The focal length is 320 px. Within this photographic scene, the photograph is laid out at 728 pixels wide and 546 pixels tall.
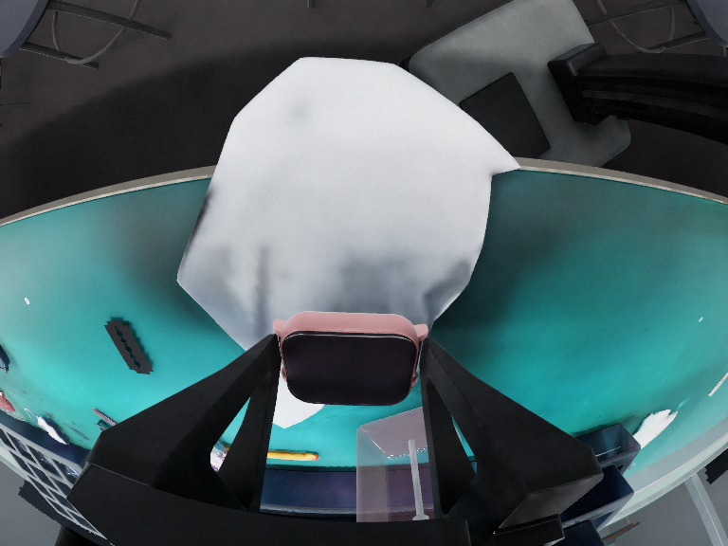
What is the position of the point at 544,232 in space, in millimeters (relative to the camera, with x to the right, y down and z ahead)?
(80, -18, 126)

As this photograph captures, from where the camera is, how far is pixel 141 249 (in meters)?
0.13

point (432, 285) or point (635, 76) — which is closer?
point (432, 285)

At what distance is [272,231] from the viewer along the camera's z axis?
4.73 inches

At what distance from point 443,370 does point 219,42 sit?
37.22 inches

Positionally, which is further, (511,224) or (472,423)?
(511,224)

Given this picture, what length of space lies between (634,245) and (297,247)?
0.17 m

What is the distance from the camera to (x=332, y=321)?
101mm

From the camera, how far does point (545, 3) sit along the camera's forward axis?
44.4cm

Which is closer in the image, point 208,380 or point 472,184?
point 208,380

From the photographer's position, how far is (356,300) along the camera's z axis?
135mm

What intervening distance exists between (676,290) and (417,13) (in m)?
0.83

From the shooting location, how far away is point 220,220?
0.12m

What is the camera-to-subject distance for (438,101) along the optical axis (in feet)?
0.32

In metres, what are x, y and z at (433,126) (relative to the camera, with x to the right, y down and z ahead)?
(0.024, -0.051, 0.102)

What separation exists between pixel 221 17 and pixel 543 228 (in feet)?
3.09

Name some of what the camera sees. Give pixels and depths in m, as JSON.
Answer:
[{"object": "pink watch case", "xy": [311, 344], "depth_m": 0.100}, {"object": "dark razor blade", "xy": [145, 364], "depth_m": 0.160}, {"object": "white cloth", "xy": [281, 207], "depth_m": 0.115}]

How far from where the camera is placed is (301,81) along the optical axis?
9.4 cm
